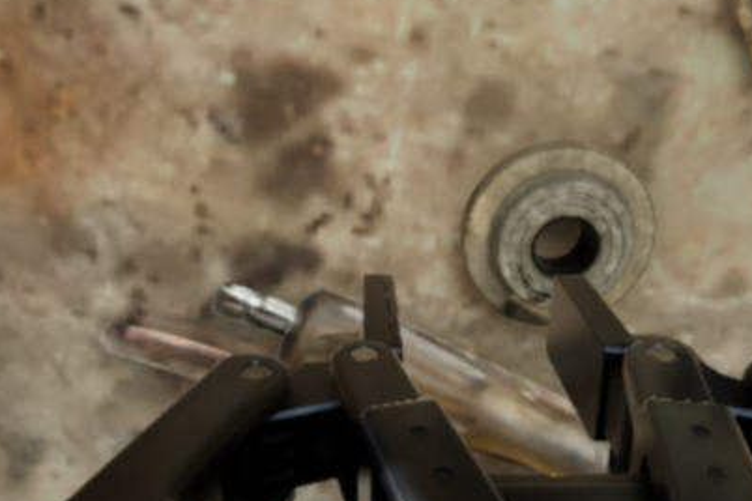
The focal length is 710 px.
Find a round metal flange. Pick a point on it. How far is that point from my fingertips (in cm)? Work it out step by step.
Where the fingertips would meet: pixel (470, 310), depth ≈ 17.2 cm
Round metal flange: pixel (562, 169), depth ≈ 20.7 cm
Ahead = object depth - fingertip depth = 20.7 - 17.2 = 3.5 cm
Right of the fingertips ≈ 3.2 cm
Down from the fingertips ≈ -3.8 cm
Distance = √(ahead² + right² + down²) = √(3.5² + 3.2² + (-3.8)²) = 6.1 cm
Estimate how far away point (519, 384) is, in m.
0.22
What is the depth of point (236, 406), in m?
0.11
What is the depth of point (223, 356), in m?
0.23
